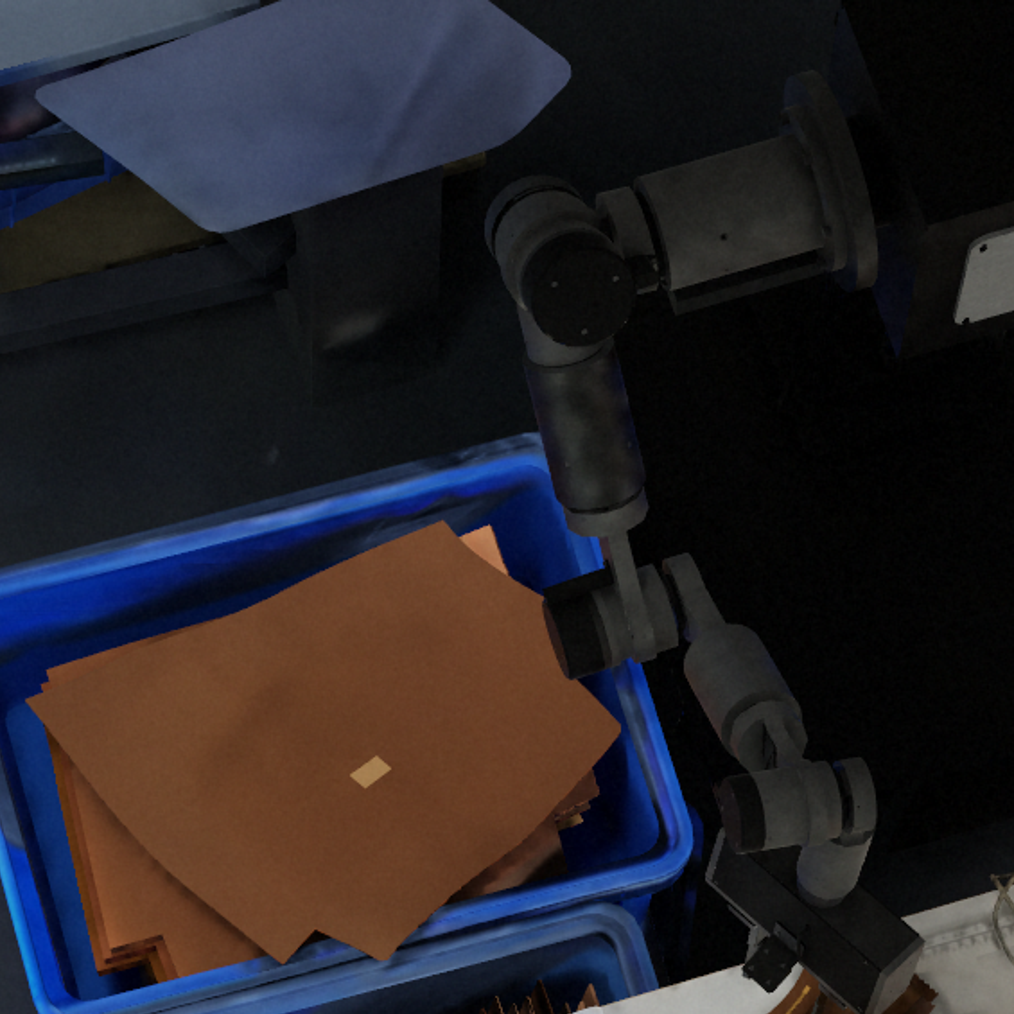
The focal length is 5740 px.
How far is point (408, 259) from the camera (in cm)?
498.0
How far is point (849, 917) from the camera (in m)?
4.05
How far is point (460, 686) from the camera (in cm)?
439.4
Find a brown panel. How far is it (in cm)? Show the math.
Position in the image: (392, 799)
Endpoints: (160, 865), (522, 585)
Size in pixels = sqrt((522 - 160)**2 + (865 - 585)**2) = 458 px
True size ~ 35.8 cm
Depth = focal length * true size / size in pixels = 5740 * 35.8 / 458 = 448.7 cm
